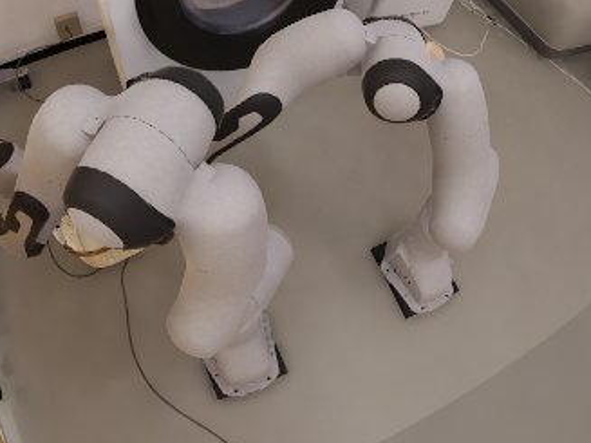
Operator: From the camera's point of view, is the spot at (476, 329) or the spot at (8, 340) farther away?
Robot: The spot at (476, 329), I'd say.
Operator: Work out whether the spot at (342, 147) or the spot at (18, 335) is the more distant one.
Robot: Probably the spot at (342, 147).
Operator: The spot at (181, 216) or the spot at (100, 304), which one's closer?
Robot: The spot at (181, 216) is closer.
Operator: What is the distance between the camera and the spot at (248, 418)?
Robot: Approximately 0.946m.
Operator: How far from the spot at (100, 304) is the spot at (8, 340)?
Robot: roughly 0.266m
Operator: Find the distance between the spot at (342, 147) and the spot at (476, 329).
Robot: Best guess: 0.640m.
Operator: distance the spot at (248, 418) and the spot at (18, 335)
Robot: Around 0.601m.
